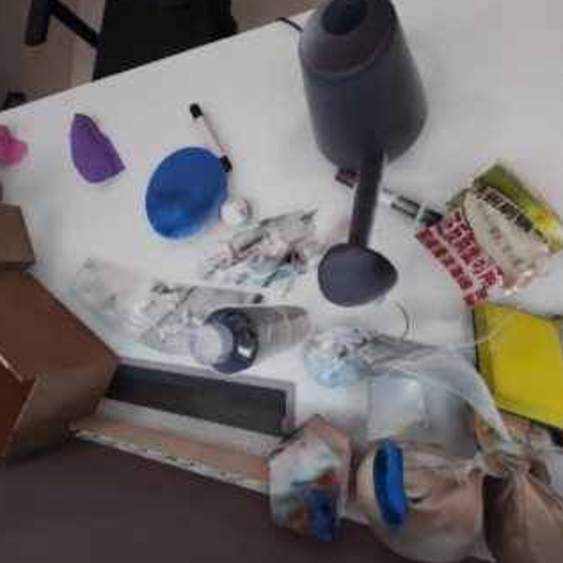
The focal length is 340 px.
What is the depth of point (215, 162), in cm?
53.7
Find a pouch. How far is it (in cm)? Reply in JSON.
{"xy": [407, 487], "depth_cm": 30.4}
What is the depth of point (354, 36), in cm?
30.6
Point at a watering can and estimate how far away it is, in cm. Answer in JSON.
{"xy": [361, 132], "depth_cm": 37.6}
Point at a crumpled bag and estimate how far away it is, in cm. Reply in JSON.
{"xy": [308, 485], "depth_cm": 36.8}
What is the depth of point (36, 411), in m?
0.49
